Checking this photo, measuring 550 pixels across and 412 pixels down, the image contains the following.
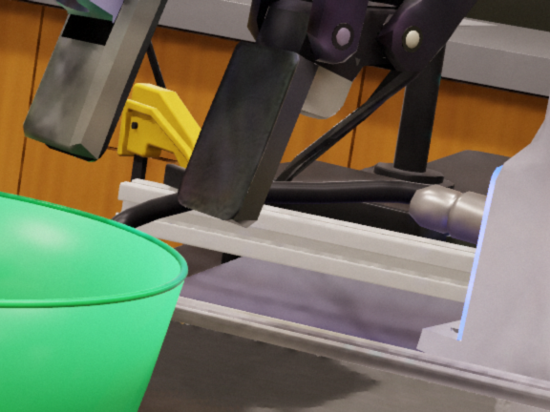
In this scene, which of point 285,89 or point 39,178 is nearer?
point 285,89

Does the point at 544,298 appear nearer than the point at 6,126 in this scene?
Yes

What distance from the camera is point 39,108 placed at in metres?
0.398

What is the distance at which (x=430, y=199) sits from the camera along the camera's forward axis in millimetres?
912

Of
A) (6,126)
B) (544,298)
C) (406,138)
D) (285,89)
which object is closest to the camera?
(285,89)

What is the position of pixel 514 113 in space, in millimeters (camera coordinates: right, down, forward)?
(256, -99, 2150)

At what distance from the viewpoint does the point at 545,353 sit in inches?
30.60

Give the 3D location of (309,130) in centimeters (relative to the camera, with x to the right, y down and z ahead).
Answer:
(3.9, -8.5, 223.9)

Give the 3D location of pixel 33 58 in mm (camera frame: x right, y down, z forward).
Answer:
(-283, -173, 2360)

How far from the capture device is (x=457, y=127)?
2.175 meters

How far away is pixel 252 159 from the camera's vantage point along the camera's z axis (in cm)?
41.4

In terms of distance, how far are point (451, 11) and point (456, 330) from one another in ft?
1.454

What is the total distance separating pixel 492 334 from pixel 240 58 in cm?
40.0

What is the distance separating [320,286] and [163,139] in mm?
144

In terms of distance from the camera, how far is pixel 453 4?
17.09 inches

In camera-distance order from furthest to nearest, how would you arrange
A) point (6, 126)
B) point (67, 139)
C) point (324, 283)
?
point (6, 126) > point (324, 283) > point (67, 139)

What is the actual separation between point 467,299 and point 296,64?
0.427m

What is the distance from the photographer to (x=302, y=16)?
421 mm

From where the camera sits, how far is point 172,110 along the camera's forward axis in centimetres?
108.7

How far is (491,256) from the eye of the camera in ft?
2.683

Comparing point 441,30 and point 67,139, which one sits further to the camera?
point 441,30

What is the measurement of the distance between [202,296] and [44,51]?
4.756 feet

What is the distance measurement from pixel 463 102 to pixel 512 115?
0.056 meters
